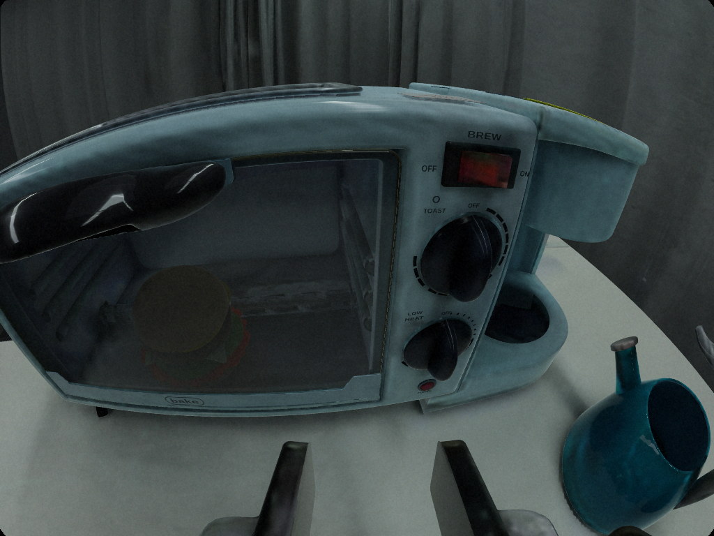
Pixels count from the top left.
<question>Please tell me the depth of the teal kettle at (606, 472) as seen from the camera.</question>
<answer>11.3 cm</answer>
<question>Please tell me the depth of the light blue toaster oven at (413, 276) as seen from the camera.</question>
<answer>12.3 cm</answer>
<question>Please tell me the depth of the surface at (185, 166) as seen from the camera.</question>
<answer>7.2 cm</answer>
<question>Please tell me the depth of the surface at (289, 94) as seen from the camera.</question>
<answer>9.4 cm</answer>
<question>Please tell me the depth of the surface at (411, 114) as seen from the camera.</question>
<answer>8.6 cm</answer>
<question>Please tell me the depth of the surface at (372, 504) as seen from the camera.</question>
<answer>15.1 cm</answer>
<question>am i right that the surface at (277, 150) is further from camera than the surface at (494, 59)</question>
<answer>nope</answer>
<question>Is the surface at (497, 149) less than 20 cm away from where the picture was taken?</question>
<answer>yep</answer>
